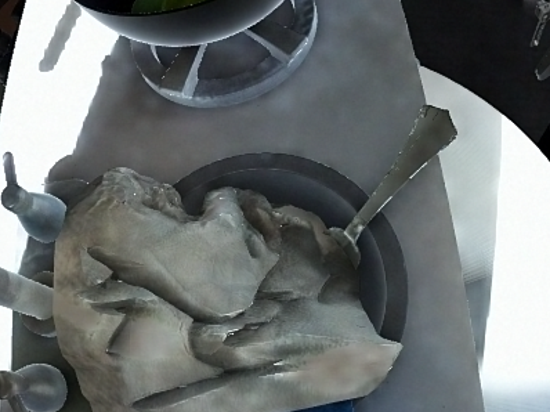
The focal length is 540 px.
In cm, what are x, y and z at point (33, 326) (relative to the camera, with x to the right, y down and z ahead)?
(-13.6, 7.0, 28.0)

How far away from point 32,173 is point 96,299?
0.147 metres

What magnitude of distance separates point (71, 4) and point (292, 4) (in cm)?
18.4

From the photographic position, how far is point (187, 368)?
0.246m

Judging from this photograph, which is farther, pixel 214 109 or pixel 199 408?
pixel 214 109

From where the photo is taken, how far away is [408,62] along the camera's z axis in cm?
32.5

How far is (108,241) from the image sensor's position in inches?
9.95

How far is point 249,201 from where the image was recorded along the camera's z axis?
1.038 ft

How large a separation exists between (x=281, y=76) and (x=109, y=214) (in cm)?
14.1

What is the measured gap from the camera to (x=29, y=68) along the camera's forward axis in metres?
0.377

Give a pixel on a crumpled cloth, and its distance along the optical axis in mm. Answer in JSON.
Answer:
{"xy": [170, 325], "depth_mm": 246}

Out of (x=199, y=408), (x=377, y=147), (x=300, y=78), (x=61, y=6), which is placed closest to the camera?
(x=199, y=408)

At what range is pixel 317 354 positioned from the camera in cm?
25.3

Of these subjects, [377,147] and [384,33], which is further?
[384,33]

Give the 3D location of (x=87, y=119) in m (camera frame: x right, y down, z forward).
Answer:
(-0.129, -0.057, 0.350)

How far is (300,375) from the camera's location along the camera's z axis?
249mm

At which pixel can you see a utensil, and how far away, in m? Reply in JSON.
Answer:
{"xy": [431, 119], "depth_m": 0.233}

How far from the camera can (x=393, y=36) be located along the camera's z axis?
333 millimetres

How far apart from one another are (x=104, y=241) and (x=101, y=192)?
2.8cm
